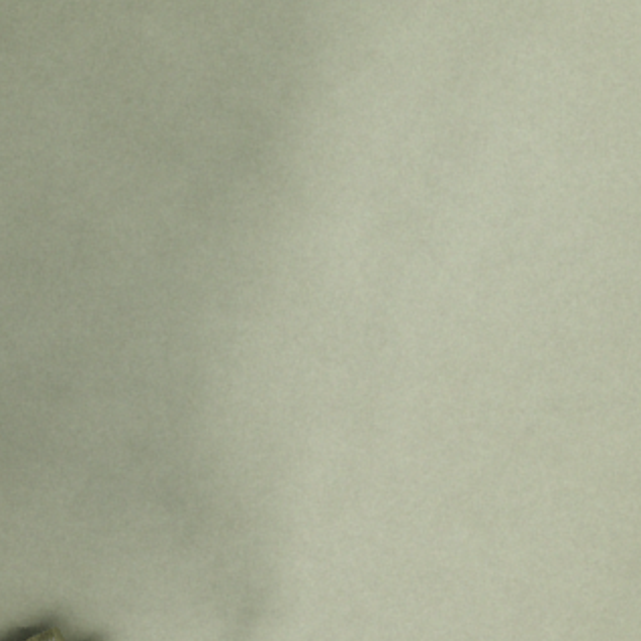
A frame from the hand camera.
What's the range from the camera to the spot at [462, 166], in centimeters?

About 14.6 centimeters

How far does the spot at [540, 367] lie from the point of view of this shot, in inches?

About 6.2 inches

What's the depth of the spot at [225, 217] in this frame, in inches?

About 5.5 inches

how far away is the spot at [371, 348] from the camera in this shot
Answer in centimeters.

About 15.0 centimeters

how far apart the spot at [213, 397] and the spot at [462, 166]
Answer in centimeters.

About 7.0 centimeters

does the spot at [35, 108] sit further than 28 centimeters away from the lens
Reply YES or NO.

NO

